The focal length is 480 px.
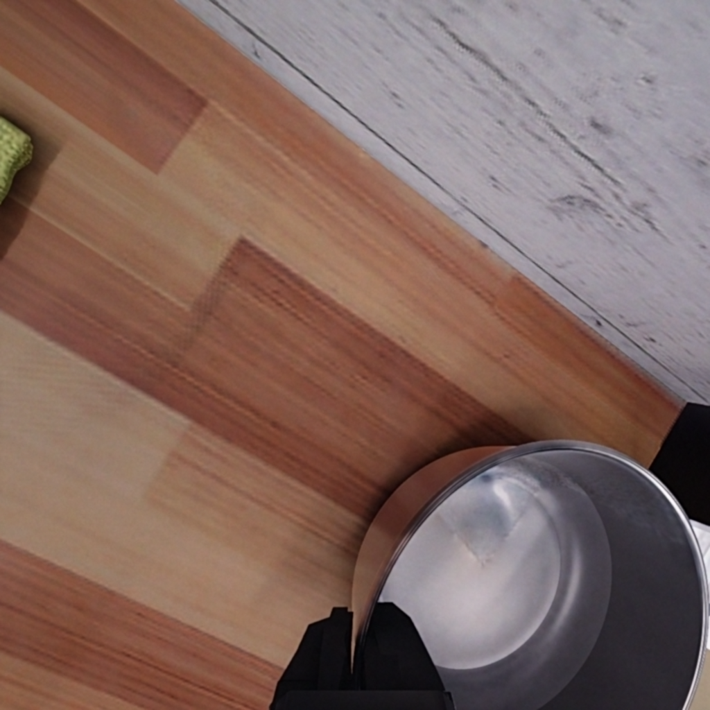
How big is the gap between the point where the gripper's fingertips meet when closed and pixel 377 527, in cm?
3.2

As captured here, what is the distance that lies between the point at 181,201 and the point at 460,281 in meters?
0.099

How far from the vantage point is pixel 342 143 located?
16.1cm

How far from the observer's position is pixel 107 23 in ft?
0.465

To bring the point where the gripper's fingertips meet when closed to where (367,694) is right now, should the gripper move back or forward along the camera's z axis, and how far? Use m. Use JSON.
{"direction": "back", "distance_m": 0.065}

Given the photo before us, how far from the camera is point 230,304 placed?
0.512 ft

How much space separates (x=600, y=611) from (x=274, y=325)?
0.530 feet

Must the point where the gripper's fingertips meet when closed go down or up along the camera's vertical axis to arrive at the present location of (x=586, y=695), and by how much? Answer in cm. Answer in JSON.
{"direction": "down", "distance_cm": 3.7}

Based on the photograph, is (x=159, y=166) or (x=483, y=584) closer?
(x=159, y=166)

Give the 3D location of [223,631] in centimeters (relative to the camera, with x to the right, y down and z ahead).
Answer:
(-4.5, 9.5, 16.3)

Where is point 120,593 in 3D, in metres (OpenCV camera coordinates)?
(-0.076, 0.077, 0.154)

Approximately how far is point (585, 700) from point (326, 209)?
0.194 m

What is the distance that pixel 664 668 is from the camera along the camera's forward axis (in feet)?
0.514

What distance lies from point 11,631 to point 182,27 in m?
0.194

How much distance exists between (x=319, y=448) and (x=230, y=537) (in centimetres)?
4.2

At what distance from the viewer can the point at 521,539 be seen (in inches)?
7.30

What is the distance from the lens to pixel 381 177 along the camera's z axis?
0.542ft

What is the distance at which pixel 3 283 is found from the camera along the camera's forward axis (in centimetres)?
14.0

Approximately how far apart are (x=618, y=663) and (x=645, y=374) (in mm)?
109

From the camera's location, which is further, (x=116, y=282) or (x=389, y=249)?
(x=389, y=249)

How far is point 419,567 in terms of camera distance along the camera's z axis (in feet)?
0.578

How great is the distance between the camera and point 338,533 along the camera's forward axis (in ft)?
0.560

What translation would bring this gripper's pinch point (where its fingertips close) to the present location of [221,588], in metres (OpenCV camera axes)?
(-0.047, -0.005, 0.022)

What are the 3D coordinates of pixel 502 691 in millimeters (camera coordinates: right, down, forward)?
(56, 127, 180)
